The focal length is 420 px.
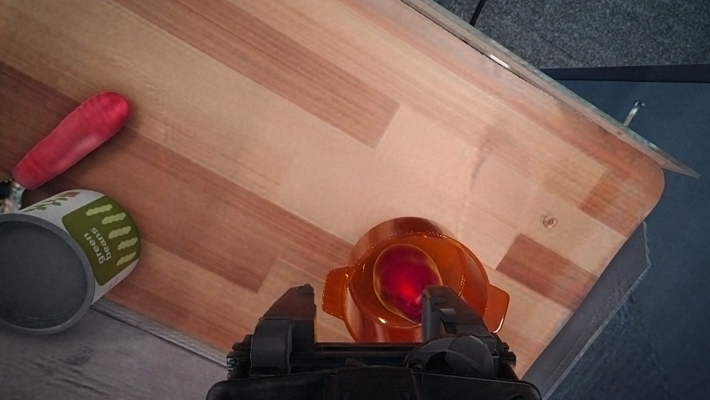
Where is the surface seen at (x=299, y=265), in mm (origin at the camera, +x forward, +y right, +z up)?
(268, -35, -42)

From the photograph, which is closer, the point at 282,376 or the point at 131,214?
the point at 282,376

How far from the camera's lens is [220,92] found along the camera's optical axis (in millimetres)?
238

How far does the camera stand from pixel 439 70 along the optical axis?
23.9cm

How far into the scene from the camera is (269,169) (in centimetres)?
25.1

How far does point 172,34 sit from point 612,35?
2.533 feet

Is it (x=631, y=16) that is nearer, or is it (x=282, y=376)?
(x=282, y=376)

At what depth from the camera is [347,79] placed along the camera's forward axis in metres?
0.24

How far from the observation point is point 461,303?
0.17m

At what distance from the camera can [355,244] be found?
10.46 inches

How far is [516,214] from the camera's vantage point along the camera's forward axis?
26.4 centimetres

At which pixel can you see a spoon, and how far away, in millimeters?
[78,132], 228 millimeters

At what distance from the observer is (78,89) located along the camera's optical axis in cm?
23.6

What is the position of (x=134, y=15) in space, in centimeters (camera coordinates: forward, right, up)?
(22.6, -11.8, 9.9)

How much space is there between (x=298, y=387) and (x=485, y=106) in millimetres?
187

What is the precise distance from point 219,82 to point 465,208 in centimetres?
16.3

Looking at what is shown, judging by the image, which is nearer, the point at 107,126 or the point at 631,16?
the point at 107,126

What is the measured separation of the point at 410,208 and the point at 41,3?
0.23m
